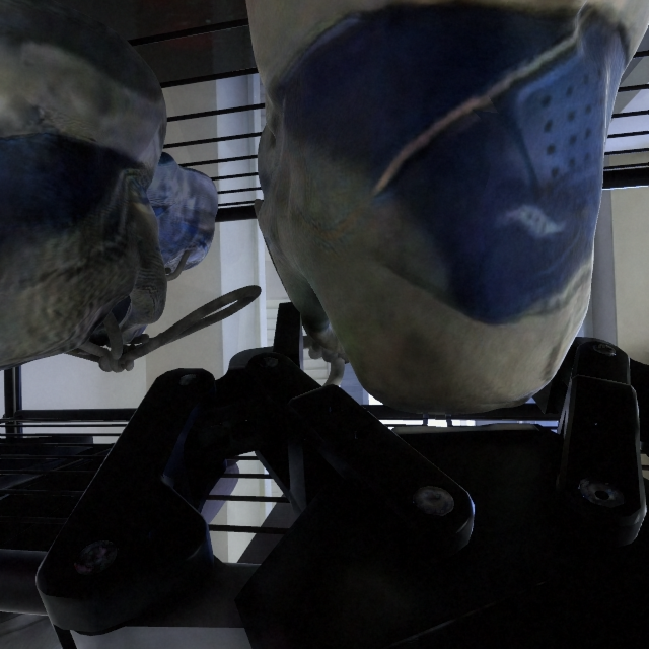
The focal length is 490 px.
<question>Is the spot at 320,277 more in the foreground than the black shoe rack at 12,387?</question>
<answer>Yes.</answer>
<question>depth from camera for the spot at 552,248
Answer in inches. Roughly is fine. Tell me briefly.</question>
<answer>It's roughly 3in from the lens.</answer>
<question>Range to the spot at 440,171 in inches? Roughly is fine. Tell me briefly.</question>
<answer>I'd say 3in.</answer>
<question>Where along the depth axis is the spot at 465,161, counting from the camera in inches? Roughly is fine. Tell me briefly.</question>
<answer>Around 3in.</answer>
